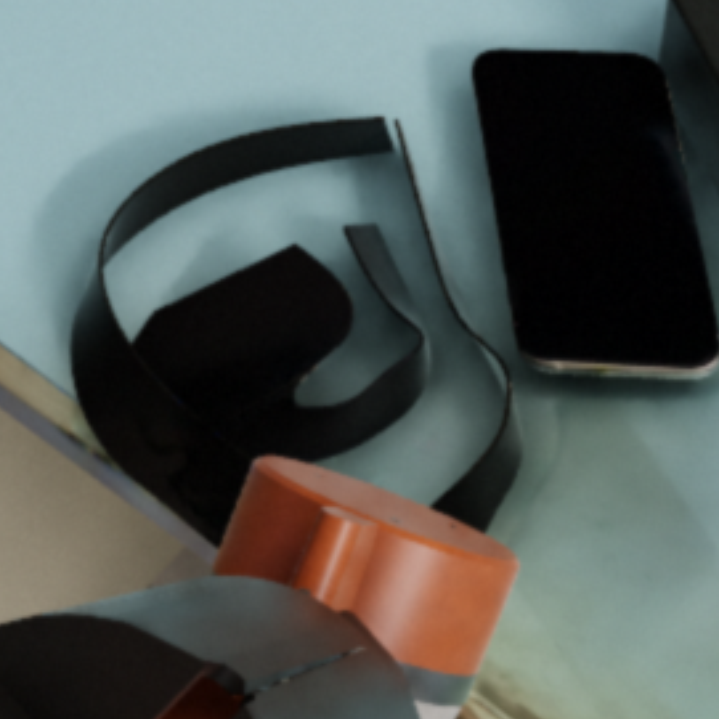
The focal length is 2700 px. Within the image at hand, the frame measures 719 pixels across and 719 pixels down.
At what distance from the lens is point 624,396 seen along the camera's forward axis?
40.85 inches

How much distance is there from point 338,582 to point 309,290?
28.4 centimetres

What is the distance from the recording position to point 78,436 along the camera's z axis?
104.7cm

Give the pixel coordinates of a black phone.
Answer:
[622,200]

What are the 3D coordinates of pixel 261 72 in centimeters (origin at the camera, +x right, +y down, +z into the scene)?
(-4.1, -11.9, 112.1)

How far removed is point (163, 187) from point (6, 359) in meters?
0.092

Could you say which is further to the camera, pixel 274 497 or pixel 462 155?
pixel 462 155

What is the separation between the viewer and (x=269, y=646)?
663mm

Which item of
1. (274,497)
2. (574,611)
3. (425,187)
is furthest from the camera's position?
(425,187)

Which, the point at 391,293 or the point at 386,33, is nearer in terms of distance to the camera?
the point at 391,293

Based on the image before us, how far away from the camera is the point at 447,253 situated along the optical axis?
3.521 feet

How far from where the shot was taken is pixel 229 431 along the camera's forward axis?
1.021 meters

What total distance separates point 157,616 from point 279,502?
6.62 inches

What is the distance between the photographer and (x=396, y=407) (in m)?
1.029

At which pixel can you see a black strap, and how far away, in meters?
(192, 447), 1.007 meters

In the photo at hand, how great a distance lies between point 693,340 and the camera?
40.33 inches

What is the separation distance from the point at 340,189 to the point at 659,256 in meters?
0.134

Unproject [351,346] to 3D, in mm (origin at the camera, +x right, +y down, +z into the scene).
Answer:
(-3, -5, 1054)

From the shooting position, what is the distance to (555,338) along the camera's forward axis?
1.027 m
